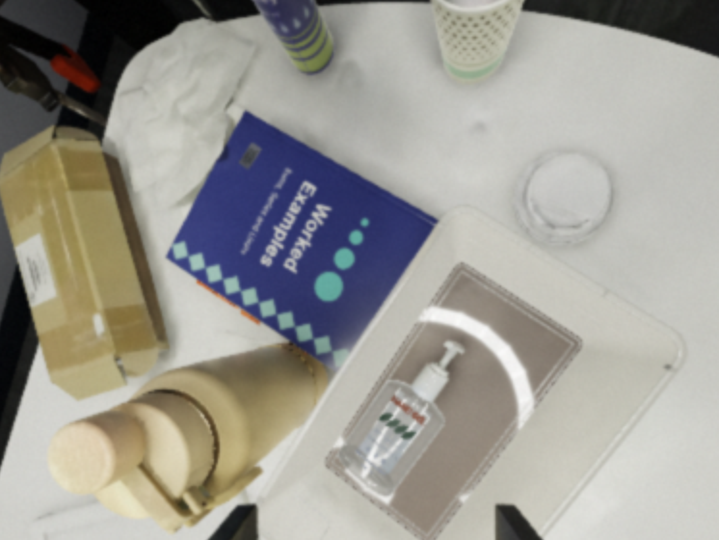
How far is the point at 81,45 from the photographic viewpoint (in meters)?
1.424

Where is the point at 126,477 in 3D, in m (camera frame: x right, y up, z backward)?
(-0.117, -0.109, -0.176)

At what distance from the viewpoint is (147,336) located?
42.9cm

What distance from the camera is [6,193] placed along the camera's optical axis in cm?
48.7

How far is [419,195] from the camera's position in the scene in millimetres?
407

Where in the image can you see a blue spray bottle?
[292, 4]

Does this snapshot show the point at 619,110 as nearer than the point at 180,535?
Yes

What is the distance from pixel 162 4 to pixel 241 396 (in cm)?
61.5

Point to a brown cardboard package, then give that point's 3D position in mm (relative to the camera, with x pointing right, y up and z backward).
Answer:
[70,303], at (-327, -51, -436)

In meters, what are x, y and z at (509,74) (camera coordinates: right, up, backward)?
(0.158, 0.188, -0.400)

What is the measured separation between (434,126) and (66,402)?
0.591 meters

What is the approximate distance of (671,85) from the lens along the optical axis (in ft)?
1.175

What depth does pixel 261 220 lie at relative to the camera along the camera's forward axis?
40.2 cm

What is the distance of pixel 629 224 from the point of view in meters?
0.348

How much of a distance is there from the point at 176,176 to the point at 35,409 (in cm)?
38.6

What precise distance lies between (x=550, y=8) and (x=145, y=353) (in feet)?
4.350

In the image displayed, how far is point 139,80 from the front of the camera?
0.520 meters

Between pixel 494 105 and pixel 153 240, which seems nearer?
pixel 494 105
